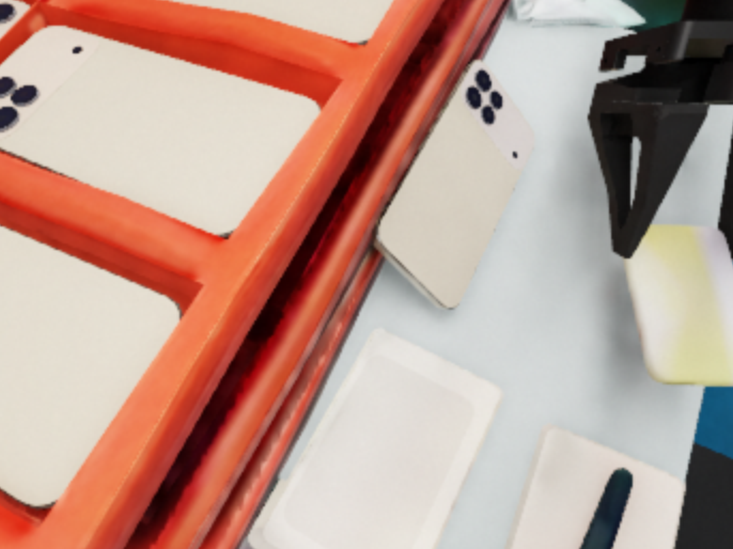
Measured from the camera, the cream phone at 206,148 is two hundred two millimetres away.
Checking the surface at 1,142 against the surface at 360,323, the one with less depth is the surface at 1,142.
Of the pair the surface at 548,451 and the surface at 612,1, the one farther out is the surface at 612,1.
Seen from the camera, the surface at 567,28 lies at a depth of four hundred seventy-one millimetres.
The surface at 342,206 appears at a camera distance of two hundred forty-nine millimetres.
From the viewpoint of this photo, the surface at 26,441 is one hundred thirty-three millimetres away.
